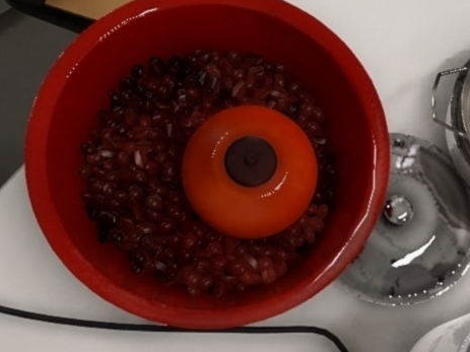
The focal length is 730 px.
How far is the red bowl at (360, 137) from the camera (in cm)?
32.6
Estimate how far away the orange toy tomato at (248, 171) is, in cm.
33.3
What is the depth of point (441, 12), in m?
0.423
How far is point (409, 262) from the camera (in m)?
0.373
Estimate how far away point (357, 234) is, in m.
0.326
